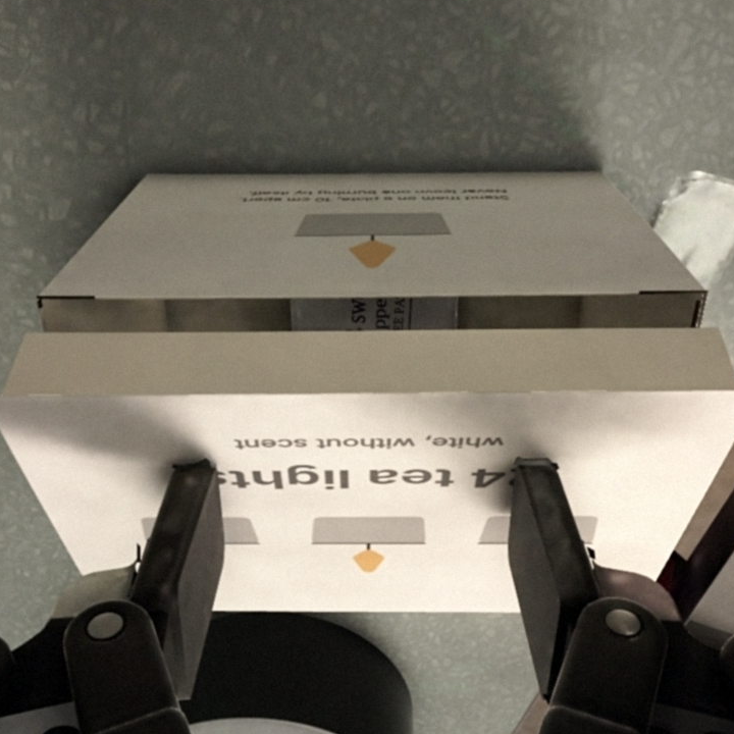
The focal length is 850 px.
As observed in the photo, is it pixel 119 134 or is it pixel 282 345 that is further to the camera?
pixel 119 134

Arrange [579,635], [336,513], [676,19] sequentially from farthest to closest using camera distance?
[676,19], [336,513], [579,635]

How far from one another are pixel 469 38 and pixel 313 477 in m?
0.13

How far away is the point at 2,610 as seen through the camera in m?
0.33

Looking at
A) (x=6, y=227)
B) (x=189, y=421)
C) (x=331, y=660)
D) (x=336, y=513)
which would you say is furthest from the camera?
(x=331, y=660)

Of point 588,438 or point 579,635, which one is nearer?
point 579,635

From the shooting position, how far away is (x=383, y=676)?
0.33 meters

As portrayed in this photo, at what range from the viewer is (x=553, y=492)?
14.9cm

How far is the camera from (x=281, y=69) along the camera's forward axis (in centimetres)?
23.3

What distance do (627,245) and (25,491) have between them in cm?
22.4

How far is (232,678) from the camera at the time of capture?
0.981 feet

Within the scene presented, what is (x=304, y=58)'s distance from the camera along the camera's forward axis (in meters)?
0.23

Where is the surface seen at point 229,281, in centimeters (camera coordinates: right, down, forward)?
(-2.8, -1.8, 17.5)

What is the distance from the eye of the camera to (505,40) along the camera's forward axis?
0.750 ft

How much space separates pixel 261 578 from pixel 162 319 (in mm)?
102

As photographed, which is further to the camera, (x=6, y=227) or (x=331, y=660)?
(x=331, y=660)

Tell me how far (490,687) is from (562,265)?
0.23m

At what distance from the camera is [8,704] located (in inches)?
4.42

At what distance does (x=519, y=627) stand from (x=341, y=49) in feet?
0.73

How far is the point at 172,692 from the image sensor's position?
0.11m

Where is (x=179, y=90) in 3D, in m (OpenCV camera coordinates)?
(-0.052, -0.077, 0.236)

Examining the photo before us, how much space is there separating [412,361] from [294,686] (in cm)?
18.9

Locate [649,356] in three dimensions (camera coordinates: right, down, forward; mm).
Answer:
(50, -2, 149)
